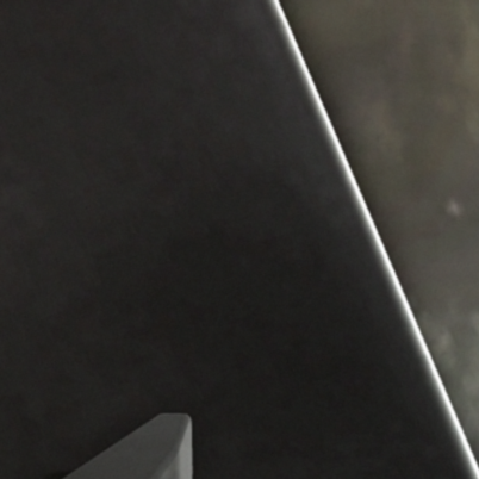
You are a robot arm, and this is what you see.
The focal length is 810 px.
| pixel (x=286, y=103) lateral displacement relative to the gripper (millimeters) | left by 7 |
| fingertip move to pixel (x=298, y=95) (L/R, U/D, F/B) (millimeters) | left by 5 / up by 45 / forward by 25 |
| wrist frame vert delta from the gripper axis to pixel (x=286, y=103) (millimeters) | up by 44 |
